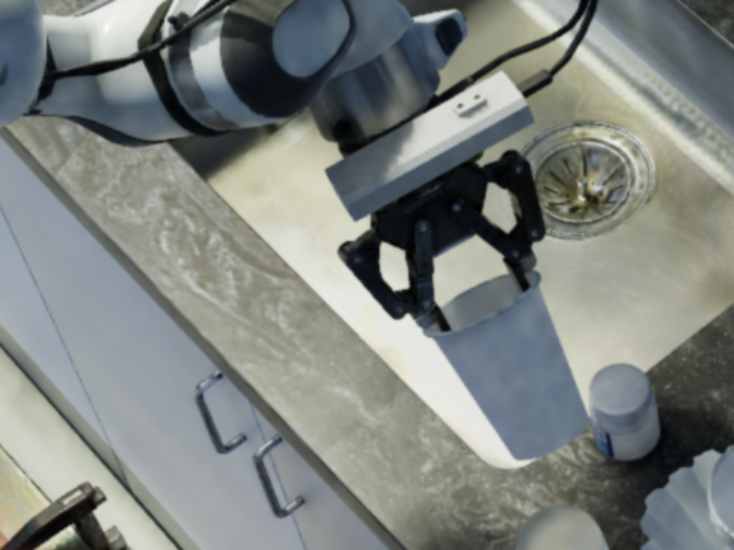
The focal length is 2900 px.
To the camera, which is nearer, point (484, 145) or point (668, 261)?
point (484, 145)

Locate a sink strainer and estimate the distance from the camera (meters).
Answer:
(576, 198), 2.469 meters

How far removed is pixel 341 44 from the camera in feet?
5.91

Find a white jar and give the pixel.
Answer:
[633, 446]

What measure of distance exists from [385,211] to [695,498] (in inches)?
12.69

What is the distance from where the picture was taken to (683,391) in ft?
7.02

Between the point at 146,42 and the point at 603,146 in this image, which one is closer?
the point at 146,42

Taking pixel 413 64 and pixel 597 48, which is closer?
pixel 413 64

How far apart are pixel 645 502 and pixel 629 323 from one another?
1.138 feet

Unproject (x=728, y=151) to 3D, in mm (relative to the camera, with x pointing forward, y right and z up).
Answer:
(2423, 303, 103)

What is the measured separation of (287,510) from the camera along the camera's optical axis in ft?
7.71

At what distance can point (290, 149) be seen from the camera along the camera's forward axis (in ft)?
8.24

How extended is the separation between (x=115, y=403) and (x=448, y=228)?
3.223 ft

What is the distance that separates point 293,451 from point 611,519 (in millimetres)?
297

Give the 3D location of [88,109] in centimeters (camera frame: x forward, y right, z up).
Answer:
(182.8, -17.6, 10.4)

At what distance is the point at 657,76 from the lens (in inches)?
97.19

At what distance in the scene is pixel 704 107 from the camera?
2433mm

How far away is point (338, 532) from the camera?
2320mm

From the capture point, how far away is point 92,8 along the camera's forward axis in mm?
1854
